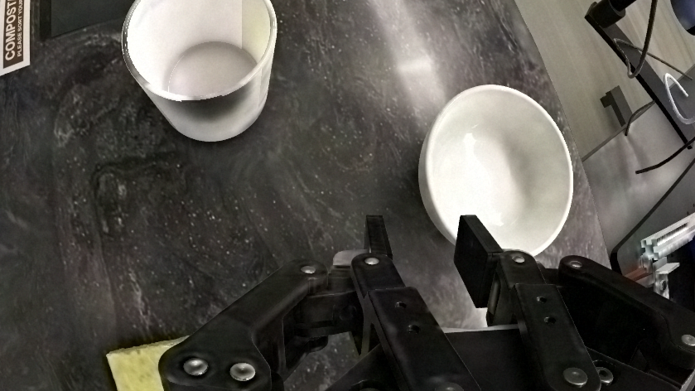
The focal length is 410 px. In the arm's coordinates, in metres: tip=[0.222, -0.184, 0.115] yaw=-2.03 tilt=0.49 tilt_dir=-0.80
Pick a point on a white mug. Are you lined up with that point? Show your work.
White mug: pixel (206, 36)
Where the gripper would land: (352, 243)
Offset right in the image ≈ -0.110 m
Offset up in the image ≈ 0.135 m
Image right, in the arm's axes = (cos(yaw), sin(yaw)) = (cos(-2.03), sin(-2.03)) = (-0.443, -0.896)
Image up, in the arm's axes = (-sin(yaw), cos(yaw)) = (0.896, -0.443)
Move = offset right × image right + offset up × image up = -0.110 × (-0.443, -0.896) + 0.135 × (0.896, -0.443) = (0.170, 0.039) m
New position = tip + move = (0.222, -0.184) + (0.170, 0.039) = (0.392, -0.145) m
Distance to move = √(0.170² + 0.039²) = 0.174 m
Lined up (within 0.02 m)? 0.174 ≥ 0.02, so no
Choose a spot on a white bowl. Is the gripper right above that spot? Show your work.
White bowl: pixel (505, 181)
Where the gripper would land: (352, 243)
Offset right in the image ≈ 0.116 m
Offset up in the image ≈ 0.046 m
Image right, in the arm's axes = (cos(yaw), sin(yaw)) = (cos(-2.03), sin(-2.03)) = (-0.443, -0.896)
Image up, in the arm's axes = (-sin(yaw), cos(yaw)) = (0.896, -0.443)
Move = offset right × image right + offset up × image up = 0.116 × (-0.443, -0.896) + 0.046 × (0.896, -0.443) = (-0.010, -0.124) m
New position = tip + move = (0.222, -0.184) + (-0.010, -0.124) = (0.212, -0.308) m
Distance to move = √((-0.010)² + (-0.124)²) = 0.124 m
Lined up (within 0.02 m)? 0.124 ≥ 0.02, so no
